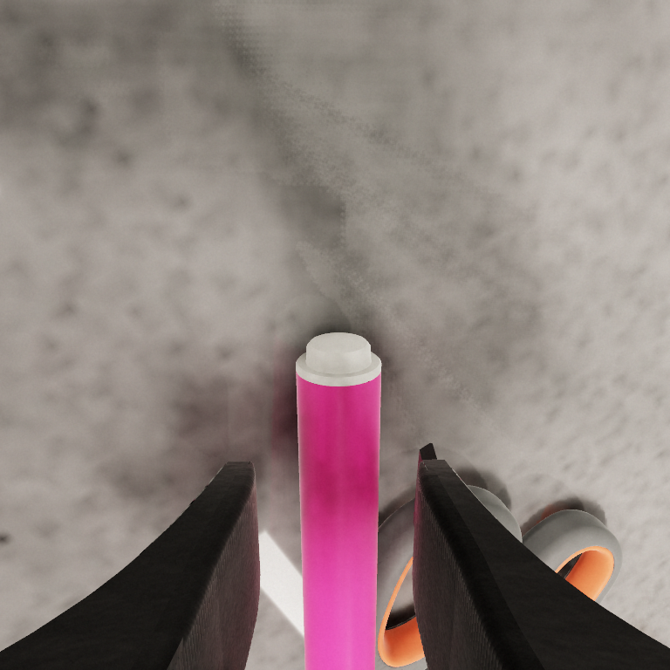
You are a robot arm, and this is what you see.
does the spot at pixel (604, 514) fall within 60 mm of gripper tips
No.
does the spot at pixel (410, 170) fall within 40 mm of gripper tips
No.
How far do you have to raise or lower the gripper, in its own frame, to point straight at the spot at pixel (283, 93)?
Up by 70 mm.
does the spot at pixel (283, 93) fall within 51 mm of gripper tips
No.
